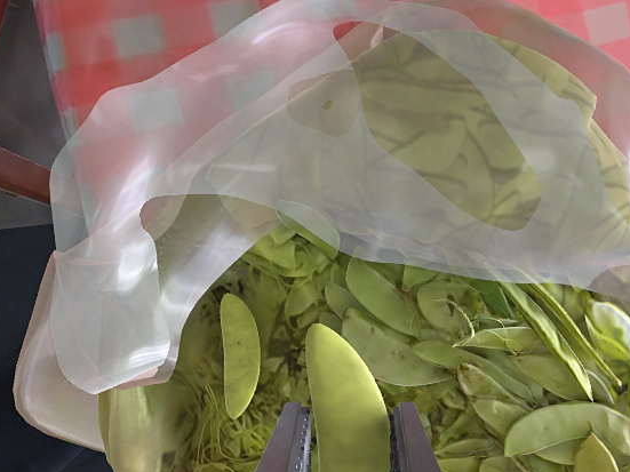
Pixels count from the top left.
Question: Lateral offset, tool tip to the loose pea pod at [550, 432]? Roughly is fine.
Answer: right: 5 inches

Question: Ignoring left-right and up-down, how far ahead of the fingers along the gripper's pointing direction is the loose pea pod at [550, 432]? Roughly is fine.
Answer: ~6 inches

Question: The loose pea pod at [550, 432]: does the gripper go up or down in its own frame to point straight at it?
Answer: down

